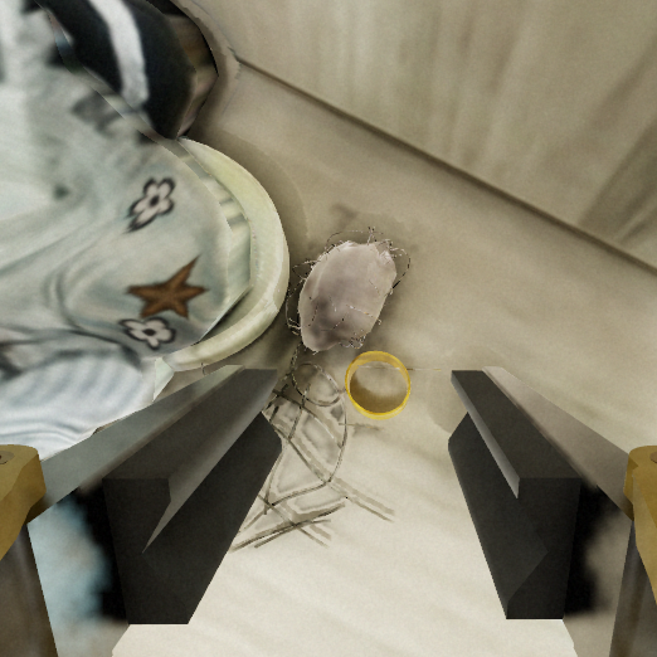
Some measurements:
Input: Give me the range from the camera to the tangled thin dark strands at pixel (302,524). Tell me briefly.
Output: Around 0.141 meters.
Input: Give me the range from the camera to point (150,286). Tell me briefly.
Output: Around 0.136 meters.
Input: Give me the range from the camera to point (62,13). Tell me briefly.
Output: Around 0.164 meters.
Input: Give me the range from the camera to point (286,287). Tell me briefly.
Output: Around 0.167 meters.
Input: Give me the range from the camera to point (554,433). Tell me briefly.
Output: Around 0.071 meters.
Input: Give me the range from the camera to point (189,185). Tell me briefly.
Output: Around 0.160 meters.
